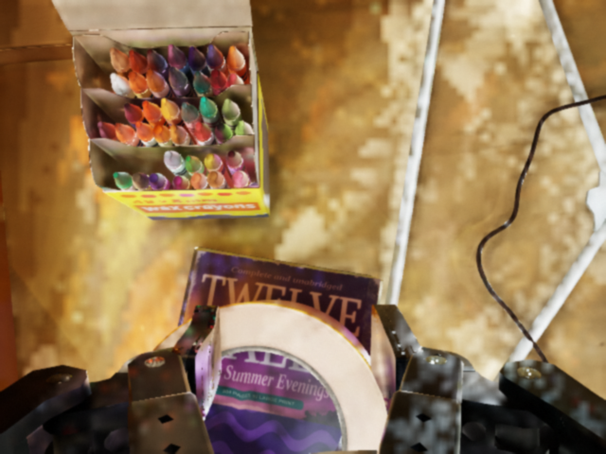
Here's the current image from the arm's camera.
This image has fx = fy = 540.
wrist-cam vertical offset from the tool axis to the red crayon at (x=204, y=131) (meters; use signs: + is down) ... -0.058
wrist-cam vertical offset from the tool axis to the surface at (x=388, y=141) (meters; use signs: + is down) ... -0.049
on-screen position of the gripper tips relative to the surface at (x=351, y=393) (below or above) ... above
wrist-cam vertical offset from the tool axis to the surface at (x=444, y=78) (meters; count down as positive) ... -0.088
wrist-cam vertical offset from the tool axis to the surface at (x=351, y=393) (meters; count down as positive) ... +0.052
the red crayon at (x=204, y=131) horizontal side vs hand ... left
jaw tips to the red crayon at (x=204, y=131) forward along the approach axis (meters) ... 0.085
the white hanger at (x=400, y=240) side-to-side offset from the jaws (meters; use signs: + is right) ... +0.060
